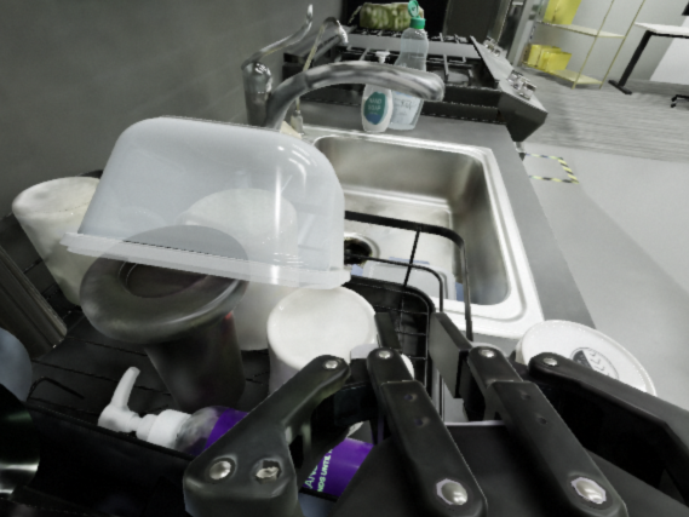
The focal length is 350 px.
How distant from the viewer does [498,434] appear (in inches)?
3.39

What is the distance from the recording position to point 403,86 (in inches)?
19.05

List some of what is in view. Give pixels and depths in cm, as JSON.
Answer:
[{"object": "black rack", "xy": [368, 218], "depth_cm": 34.0}, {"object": "plastic squeeze bottle", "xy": [417, 51], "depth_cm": 76.2}, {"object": "tap spout", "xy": [296, 84], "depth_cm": 51.7}, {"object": "clear plastic container", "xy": [296, 237], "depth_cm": 19.7}]

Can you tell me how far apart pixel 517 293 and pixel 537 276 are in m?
0.06

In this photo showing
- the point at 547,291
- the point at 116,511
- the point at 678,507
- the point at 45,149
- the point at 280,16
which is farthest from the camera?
the point at 280,16

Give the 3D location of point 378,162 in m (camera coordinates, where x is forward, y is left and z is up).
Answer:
(0.836, -0.080, 0.225)

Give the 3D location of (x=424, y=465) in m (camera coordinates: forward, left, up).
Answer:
(0.069, -0.016, -0.042)

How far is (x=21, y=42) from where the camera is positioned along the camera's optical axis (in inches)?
12.50

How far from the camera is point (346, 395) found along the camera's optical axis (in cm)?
11.0

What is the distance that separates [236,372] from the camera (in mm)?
248

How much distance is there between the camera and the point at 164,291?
0.18 m

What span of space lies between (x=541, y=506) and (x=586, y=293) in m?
2.04

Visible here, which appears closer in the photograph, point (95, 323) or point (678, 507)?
point (678, 507)

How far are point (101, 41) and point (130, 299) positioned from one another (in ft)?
1.27

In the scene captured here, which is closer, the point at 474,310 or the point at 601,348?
the point at 601,348

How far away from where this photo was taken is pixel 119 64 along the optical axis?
1.404ft

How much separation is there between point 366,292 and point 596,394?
0.29 meters

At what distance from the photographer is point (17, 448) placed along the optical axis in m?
0.11
